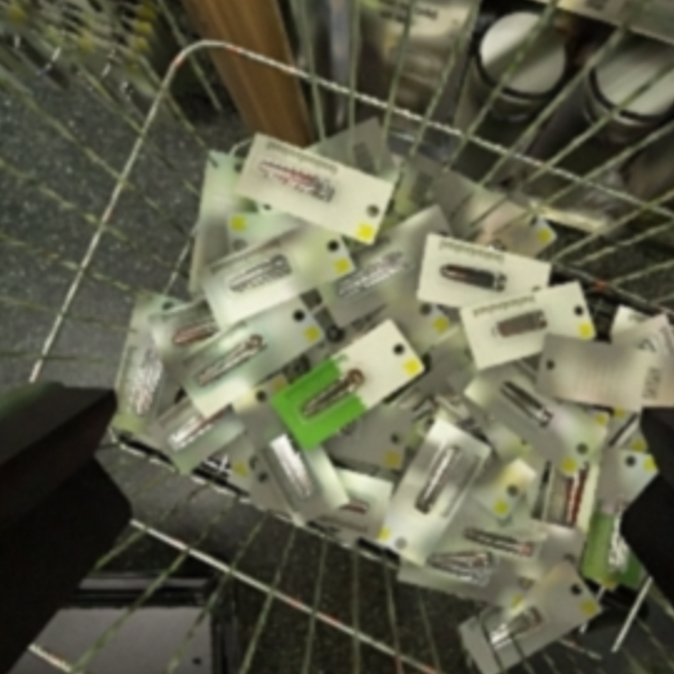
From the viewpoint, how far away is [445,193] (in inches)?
20.77

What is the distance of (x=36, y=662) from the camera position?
2.016 ft

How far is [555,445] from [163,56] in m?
0.52

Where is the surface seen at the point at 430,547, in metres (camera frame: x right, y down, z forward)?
(0.084, 0.188, 0.474)

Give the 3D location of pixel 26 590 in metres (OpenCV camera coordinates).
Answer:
(-0.034, 0.030, 0.066)

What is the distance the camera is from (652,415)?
0.256 feet

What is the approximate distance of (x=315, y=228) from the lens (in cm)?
51.0

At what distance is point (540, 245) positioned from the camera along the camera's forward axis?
51.8cm

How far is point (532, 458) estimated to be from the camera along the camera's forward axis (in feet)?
1.63

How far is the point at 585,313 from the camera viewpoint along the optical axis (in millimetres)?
511

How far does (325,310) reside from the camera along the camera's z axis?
523 millimetres

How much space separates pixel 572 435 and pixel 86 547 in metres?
0.47
